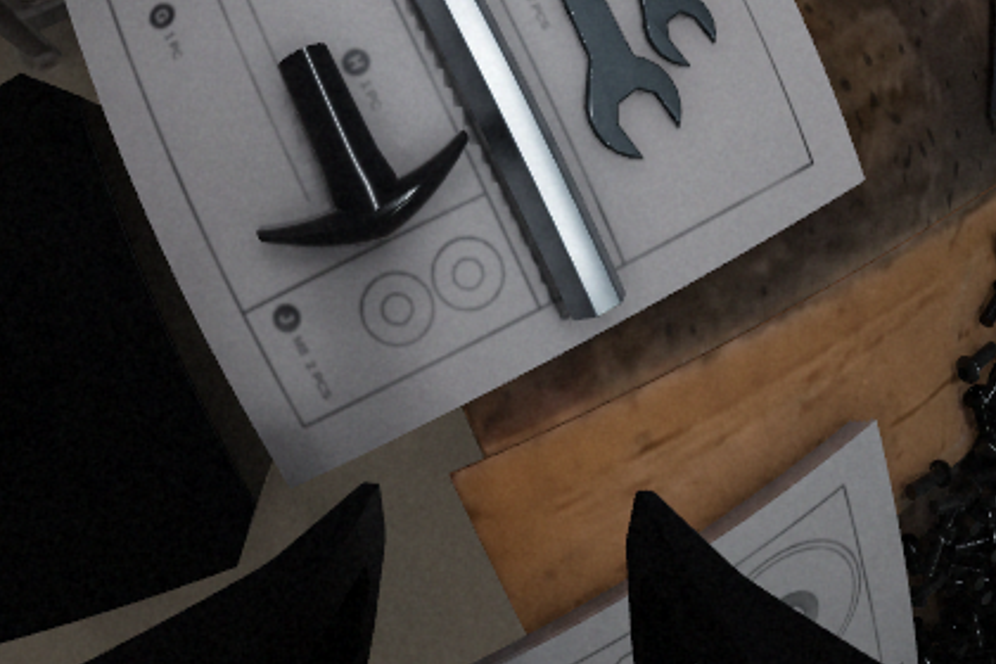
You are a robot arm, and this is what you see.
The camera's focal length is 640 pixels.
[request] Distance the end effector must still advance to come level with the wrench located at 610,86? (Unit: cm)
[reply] 11.5 centimeters
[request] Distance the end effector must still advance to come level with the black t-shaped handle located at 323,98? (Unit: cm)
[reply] 8.1 centimeters
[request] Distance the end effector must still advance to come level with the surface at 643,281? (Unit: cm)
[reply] 10.1 centimeters
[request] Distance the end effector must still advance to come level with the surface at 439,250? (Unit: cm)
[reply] 9.1 centimeters
